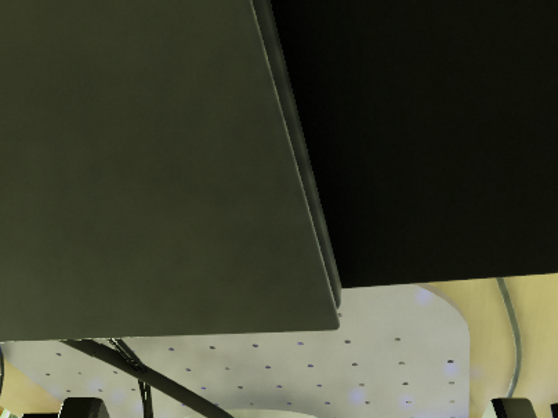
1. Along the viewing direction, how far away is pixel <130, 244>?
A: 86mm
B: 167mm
B
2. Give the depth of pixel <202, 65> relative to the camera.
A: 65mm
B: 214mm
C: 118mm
C
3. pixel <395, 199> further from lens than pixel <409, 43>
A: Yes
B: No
A
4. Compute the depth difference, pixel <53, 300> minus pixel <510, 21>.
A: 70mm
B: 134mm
A
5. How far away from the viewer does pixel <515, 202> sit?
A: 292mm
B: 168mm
B
